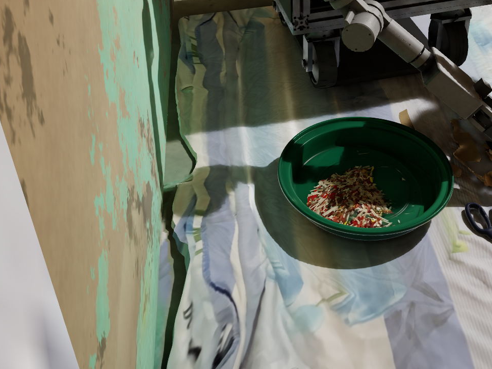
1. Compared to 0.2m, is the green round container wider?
yes
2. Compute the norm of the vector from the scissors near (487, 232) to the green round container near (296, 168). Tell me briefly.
About 0.41m, straight-line.
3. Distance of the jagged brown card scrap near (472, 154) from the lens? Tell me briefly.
1.53m.
